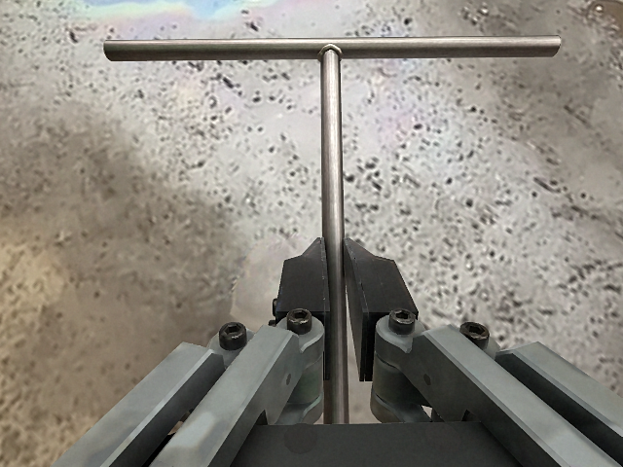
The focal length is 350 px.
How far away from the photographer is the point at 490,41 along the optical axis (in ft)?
0.49

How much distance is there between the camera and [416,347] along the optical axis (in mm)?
61

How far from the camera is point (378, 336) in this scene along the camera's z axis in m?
0.07

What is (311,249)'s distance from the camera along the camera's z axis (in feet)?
0.38

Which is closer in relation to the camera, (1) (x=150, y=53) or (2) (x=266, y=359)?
(2) (x=266, y=359)

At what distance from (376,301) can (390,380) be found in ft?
0.06

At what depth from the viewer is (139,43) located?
0.502ft

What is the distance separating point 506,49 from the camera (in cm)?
15.2

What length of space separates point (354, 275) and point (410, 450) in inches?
2.02

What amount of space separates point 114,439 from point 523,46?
0.19 m

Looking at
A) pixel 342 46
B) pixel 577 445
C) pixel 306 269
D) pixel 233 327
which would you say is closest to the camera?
pixel 577 445

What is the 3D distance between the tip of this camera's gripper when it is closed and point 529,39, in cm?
12.3

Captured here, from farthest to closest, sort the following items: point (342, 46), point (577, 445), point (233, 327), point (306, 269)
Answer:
point (342, 46)
point (306, 269)
point (233, 327)
point (577, 445)

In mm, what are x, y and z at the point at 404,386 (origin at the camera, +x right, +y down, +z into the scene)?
(19, 31, 71)

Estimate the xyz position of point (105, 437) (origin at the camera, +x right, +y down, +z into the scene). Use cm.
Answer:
(-2.4, 2.4, 4.1)

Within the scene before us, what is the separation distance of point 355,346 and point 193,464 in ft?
0.20

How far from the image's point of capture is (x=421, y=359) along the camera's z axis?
6.0 cm

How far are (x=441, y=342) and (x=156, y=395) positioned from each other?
43mm

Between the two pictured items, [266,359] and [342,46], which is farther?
[342,46]

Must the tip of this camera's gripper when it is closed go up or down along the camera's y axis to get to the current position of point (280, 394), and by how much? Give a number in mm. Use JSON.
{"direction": "down", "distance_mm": 23}

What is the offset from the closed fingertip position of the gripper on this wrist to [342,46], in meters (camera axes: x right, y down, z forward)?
(0.005, -0.085, 0.013)

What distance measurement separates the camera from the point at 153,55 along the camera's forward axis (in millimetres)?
155

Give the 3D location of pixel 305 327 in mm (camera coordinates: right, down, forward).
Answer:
(-1, 18, 68)

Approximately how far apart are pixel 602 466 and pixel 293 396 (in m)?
0.05

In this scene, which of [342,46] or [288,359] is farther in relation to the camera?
[342,46]

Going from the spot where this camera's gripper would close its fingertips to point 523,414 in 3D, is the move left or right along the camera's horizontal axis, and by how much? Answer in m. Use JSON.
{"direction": "right", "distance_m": 0.018}

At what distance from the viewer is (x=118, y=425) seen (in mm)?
42
